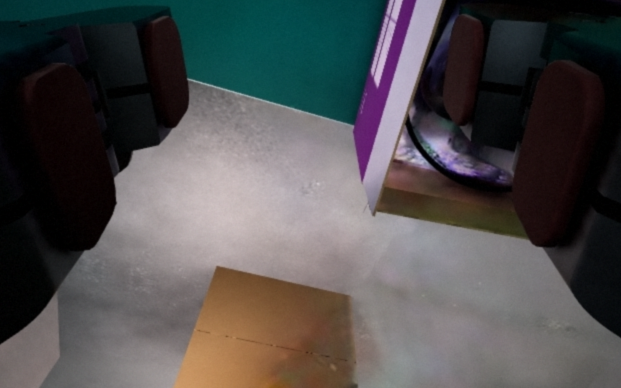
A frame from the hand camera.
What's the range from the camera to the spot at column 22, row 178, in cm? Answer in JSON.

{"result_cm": 5.9}

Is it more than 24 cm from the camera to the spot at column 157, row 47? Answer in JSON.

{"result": false}

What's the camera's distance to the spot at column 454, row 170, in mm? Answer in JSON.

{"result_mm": 351}

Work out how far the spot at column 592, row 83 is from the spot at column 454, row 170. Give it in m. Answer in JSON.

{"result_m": 0.307}

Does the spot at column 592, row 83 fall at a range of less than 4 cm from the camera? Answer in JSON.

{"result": false}

